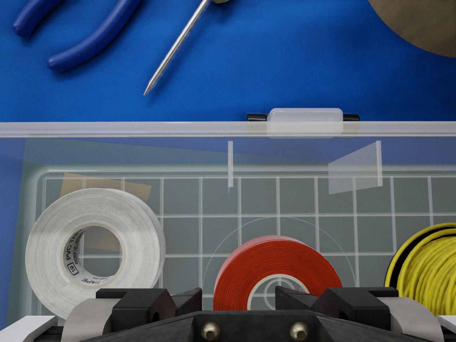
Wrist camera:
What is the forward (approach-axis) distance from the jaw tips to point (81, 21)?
0.3 in
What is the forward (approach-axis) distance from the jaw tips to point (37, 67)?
0.3 in
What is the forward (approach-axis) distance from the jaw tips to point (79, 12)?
0.3 in
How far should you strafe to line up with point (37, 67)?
left 5.1 in
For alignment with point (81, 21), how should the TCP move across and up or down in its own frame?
left 4.0 in, then up 6.9 in
